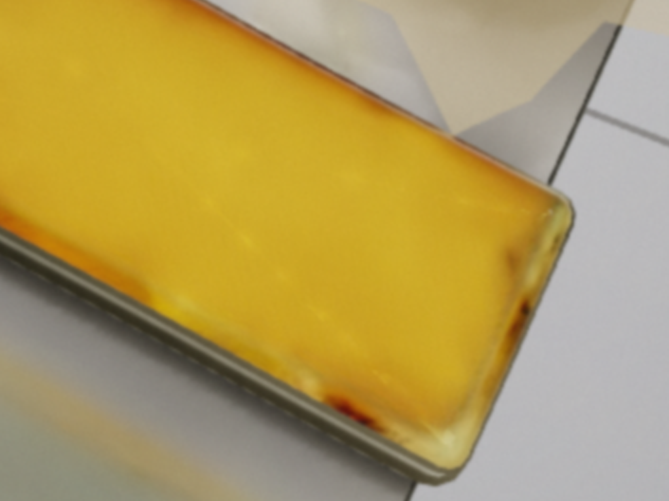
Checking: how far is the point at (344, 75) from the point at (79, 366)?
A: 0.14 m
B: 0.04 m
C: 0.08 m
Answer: A
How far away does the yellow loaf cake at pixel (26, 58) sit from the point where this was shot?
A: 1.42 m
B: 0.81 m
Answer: A
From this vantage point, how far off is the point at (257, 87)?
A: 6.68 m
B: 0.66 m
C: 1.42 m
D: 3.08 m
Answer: C
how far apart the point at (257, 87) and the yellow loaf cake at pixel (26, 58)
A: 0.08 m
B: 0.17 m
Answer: A
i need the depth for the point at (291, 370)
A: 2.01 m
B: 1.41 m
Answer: B
